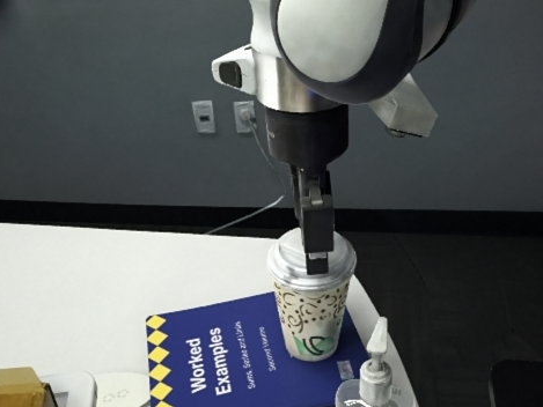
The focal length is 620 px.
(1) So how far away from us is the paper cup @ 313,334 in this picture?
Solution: 2.1 ft
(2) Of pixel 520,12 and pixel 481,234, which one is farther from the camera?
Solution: Pixel 481,234
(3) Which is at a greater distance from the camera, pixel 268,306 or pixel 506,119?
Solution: Pixel 506,119
